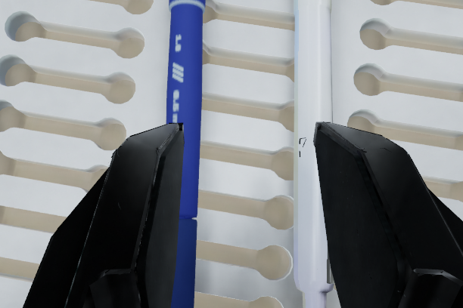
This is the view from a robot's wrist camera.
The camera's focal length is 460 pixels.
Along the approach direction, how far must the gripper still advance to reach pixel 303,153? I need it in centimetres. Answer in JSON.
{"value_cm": 2.3}

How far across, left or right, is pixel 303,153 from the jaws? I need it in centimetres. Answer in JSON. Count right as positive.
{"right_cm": 1.8}

